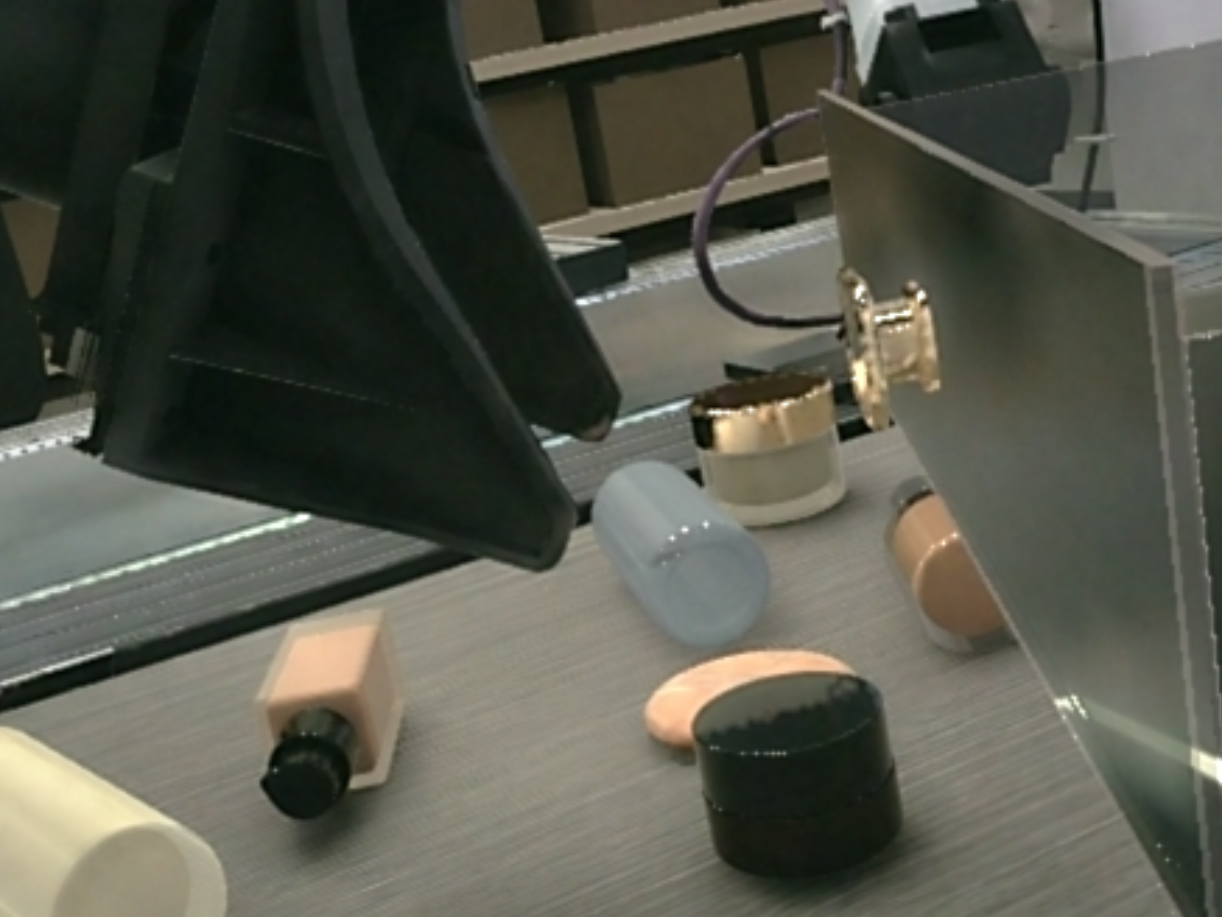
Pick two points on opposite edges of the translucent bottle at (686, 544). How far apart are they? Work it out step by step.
True size ~ 4.0 cm
Endpoints: (636, 595), (722, 509)
Size in pixels = sqrt((722 - 636)**2 + (595 - 509)**2) = 122 px
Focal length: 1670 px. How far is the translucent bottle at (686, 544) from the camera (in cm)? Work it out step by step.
Distance from the camera = focal length * true size / size in pixels = 1670 * 4.0 / 122 = 54.8 cm
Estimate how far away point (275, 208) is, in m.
0.281
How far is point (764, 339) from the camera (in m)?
0.967
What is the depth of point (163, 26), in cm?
27.5
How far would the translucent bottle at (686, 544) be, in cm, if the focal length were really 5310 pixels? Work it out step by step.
Distance from the camera = focal length * true size / size in pixels = 5310 * 4.0 / 122 = 174.1 cm
